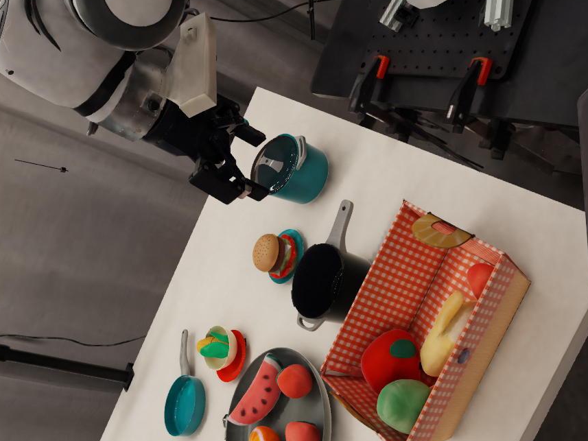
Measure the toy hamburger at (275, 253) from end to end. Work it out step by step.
Real span: about 7.9 cm
Edge pixels: (255, 243), (295, 264)
Span in the image = sqrt((295 - 255)^2 + (264 - 243)^2) = 45 px
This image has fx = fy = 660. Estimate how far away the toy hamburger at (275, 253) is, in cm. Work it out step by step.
Distance = focal length * real span / span in the image = 660 * 7.9 / 45 = 115.9 cm
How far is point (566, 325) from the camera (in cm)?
74.1
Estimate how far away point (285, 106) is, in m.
1.341
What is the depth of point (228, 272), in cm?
132.5
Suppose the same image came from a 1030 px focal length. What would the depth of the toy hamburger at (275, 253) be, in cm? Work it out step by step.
Distance = focal length * real span / span in the image = 1030 * 7.9 / 45 = 180.8 cm
